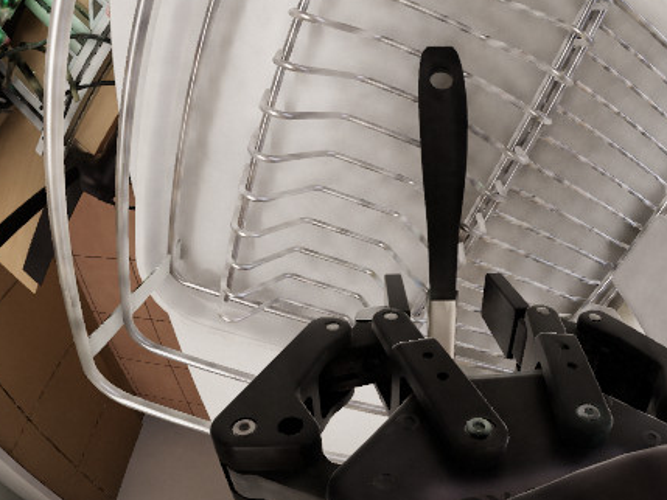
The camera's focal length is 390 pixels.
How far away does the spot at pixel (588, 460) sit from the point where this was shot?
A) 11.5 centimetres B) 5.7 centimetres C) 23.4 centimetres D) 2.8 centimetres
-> B) 5.7 centimetres
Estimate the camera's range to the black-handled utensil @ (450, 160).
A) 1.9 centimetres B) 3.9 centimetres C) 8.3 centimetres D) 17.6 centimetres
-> D) 17.6 centimetres
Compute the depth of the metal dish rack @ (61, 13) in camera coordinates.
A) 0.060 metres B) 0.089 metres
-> B) 0.089 metres
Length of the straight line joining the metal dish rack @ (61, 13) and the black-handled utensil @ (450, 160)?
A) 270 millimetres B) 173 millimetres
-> B) 173 millimetres
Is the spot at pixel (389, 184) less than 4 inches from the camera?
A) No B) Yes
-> A) No
